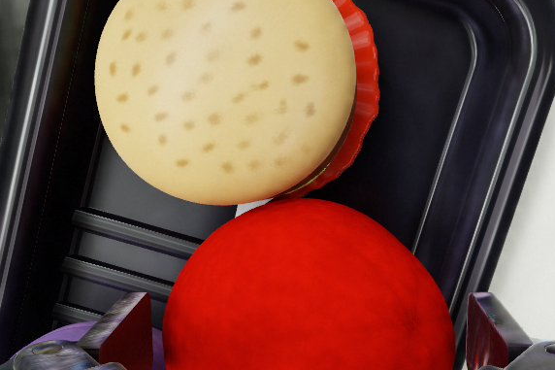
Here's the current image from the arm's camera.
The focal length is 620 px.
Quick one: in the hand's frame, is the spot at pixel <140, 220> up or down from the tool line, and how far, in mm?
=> up 18 mm
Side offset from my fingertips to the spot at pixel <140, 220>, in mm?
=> left 60 mm
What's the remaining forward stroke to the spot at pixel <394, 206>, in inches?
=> about 1.6 in
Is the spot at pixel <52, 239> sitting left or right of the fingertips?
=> left
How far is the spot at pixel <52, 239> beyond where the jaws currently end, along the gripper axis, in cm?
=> about 3.1 cm
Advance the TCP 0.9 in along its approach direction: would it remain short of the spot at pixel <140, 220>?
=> yep
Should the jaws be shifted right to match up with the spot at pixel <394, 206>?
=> yep
